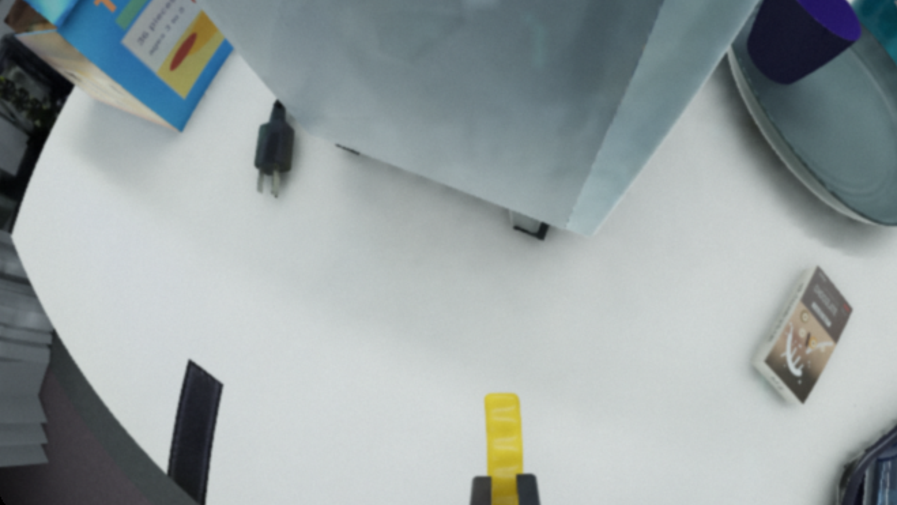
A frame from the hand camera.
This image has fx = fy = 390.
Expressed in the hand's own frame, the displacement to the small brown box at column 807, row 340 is 19.3 centimeters right, 1.9 centimeters up and 7.7 centimeters forward.
